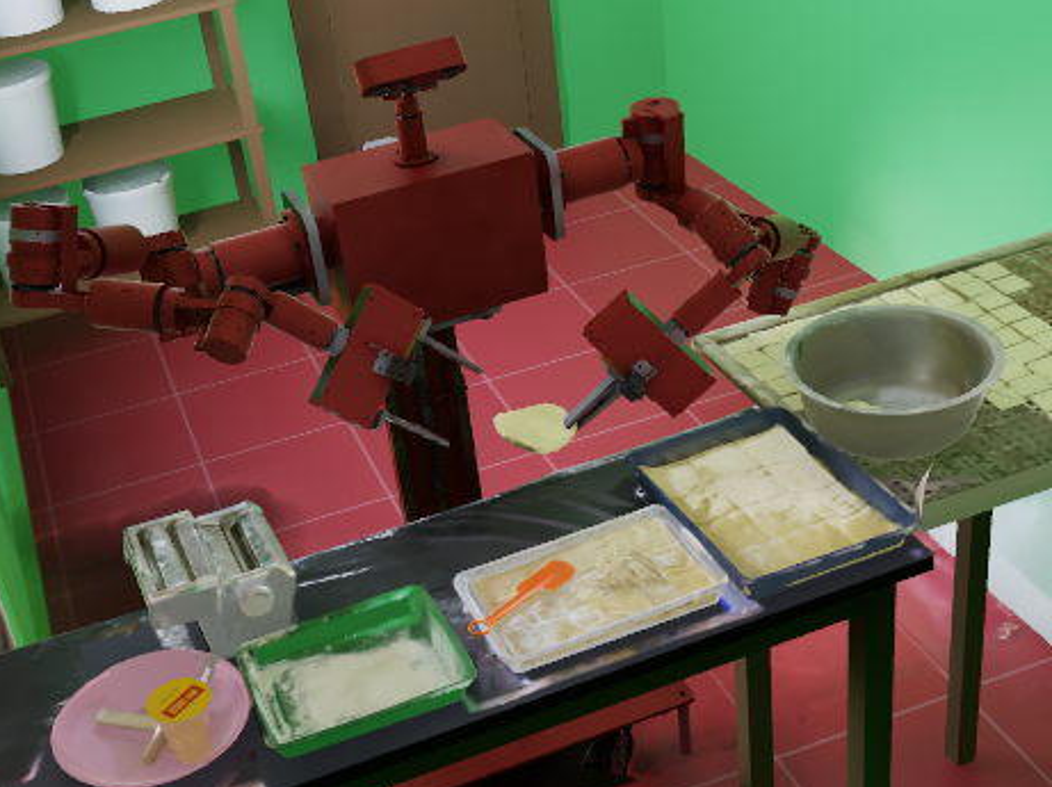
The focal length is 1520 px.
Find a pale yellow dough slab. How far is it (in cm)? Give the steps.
Position in the image: (532, 617)
Endpoints: (506, 614), (686, 549)
Apparent size = sqrt((686 - 506)**2 + (614 - 549)**2) = 191 px
Actual size ~ 25.3 cm
Depth = focal length * actual size / apparent size = 1520 * 25.3 / 191 = 201.3 cm
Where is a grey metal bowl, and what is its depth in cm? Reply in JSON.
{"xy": [916, 350], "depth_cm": 221.6}
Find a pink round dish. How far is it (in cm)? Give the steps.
Position in the image: (108, 751)
Endpoints: (52, 752), (243, 689)
Apparent size = sqrt((243 - 52)**2 + (752 - 689)**2) = 201 px
Actual size ~ 23.1 cm
Depth = focal length * actual size / apparent size = 1520 * 23.1 / 201 = 174.7 cm
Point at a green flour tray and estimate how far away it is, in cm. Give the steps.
Position in the image: (400, 658)
Endpoints: (251, 705), (456, 635)
Apparent size = sqrt((456 - 251)**2 + (705 - 635)**2) = 217 px
Actual size ~ 25.9 cm
Depth = focal length * actual size / apparent size = 1520 * 25.9 / 217 = 181.4 cm
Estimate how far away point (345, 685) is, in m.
1.848
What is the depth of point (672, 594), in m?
1.891
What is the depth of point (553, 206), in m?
2.235
